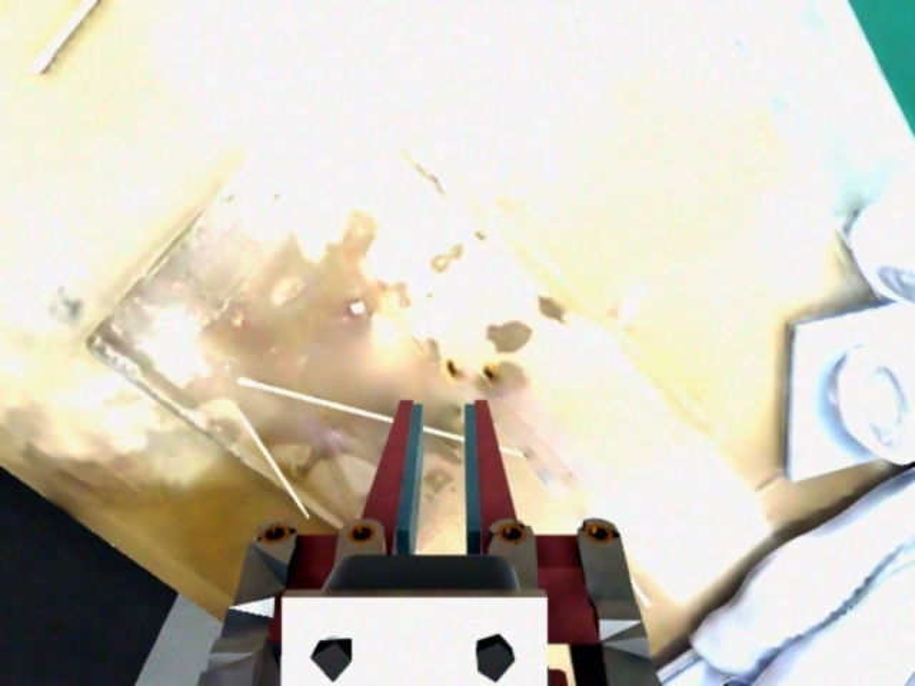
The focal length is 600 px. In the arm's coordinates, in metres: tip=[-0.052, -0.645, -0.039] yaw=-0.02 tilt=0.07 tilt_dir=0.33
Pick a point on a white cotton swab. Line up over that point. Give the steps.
White cotton swab: at (49, 52)
Spot straight below the gripper: (439, 380)
Error right in the picture ≈ -0.117 m
Error up in the picture ≈ 0.113 m
Picture right, in the arm's axes = (cos(yaw), sin(yaw)) = (cos(-0.02), sin(-0.02)) = (1.000, -0.020)
Picture up, in the arm's axes = (-sin(yaw), cos(yaw)) = (0.020, 1.000)
Move = error right × picture right + error up × picture up = -0.117 × (1.000, -0.020) + 0.113 × (0.020, 1.000) = (-0.115, 0.115) m
Goal = tip + move = (-0.052, -0.645) + (-0.115, 0.115) = (-0.167, -0.530) m
Length of the move = √((-0.115)² + 0.115²) = 0.163 m
Lined up already (within 0.02 m)? 0.163 ≥ 0.02, so no
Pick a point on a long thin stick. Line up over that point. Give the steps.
Long thin stick: at (248, 383)
Spot straight below the gripper: (439, 380)
Error right in the picture ≈ -0.071 m
Error up in the picture ≈ 0.002 m
Picture right, in the arm's axes = (cos(yaw), sin(yaw)) = (cos(-0.02), sin(-0.02)) = (1.000, -0.020)
Picture up, in the arm's axes = (-sin(yaw), cos(yaw)) = (0.020, 1.000)
Move = error right × picture right + error up × picture up = -0.071 × (1.000, -0.020) + 0.002 × (0.020, 1.000) = (-0.071, 0.003) m
Goal = tip + move = (-0.052, -0.645) + (-0.071, 0.003) = (-0.123, -0.642) m
Length of the move = √((-0.071)² + 0.003²) = 0.071 m
Lined up already (within 0.02 m)? 0.071 ≥ 0.02, so no
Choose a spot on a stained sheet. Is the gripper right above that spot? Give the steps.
Stained sheet: at (409, 307)
Spot straight below the gripper: (439, 380)
Error right in the picture ≈ -0.011 m
Error up in the picture ≈ 0.030 m
Picture right, in the arm's axes = (cos(yaw), sin(yaw)) = (cos(-0.02), sin(-0.02)) = (1.000, -0.020)
Picture up, in the arm's axes = (-sin(yaw), cos(yaw)) = (0.020, 1.000)
Move = error right × picture right + error up × picture up = -0.011 × (1.000, -0.020) + 0.030 × (0.020, 1.000) = (-0.010, 0.030) m
Goal = tip + move = (-0.052, -0.645) + (-0.010, 0.030) = (-0.062, -0.615) m
Length of the move = √((-0.010)² + 0.030²) = 0.032 m
Lined up (within 0.02 m)? 0.032 ≥ 0.02, so no
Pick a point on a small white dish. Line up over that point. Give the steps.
Small white dish: at (864, 399)
Spot straight below the gripper: (439, 380)
Error right in the picture ≈ 0.161 m
Error up in the picture ≈ -0.007 m
Picture right, in the arm's axes = (cos(yaw), sin(yaw)) = (cos(-0.02), sin(-0.02)) = (1.000, -0.020)
Picture up, in the arm's axes = (-sin(yaw), cos(yaw)) = (0.020, 1.000)
Move = error right × picture right + error up × picture up = 0.161 × (1.000, -0.020) + (-0.007) × (0.020, 1.000) = (0.161, -0.010) m
Goal = tip + move = (-0.052, -0.645) + (0.161, -0.010) = (0.109, -0.655) m
Length of the move = √(0.161² + (-0.010)²) = 0.161 m
Lined up already (within 0.02 m)? 0.161 ≥ 0.02, so no
